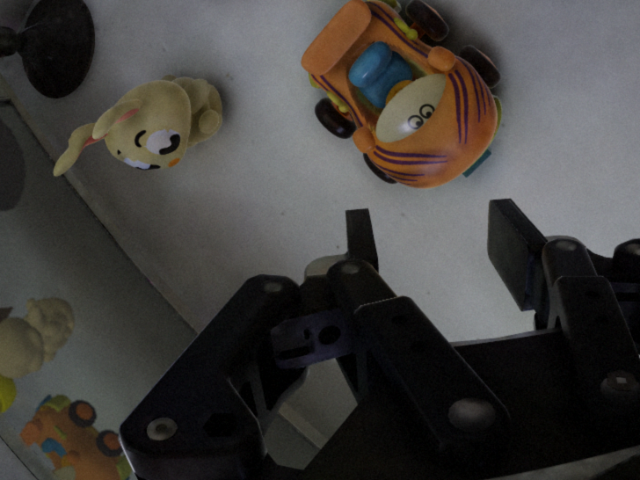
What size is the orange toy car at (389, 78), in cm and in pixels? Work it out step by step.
Physical size ~ 12.2 cm
Edges: (327, 23), (483, 161)
Apparent size = sqrt((483 - 327)**2 + (161 - 23)**2) = 208 px
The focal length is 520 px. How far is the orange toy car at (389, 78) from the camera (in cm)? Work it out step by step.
Depth = focal length * physical size / apparent size = 520 * 12.2 / 208 = 30.5 cm
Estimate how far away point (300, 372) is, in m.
0.119
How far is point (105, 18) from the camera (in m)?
0.379
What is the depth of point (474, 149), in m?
0.287
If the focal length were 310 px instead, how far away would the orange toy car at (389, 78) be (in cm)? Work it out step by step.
Depth = focal length * physical size / apparent size = 310 * 12.2 / 208 = 18.2 cm
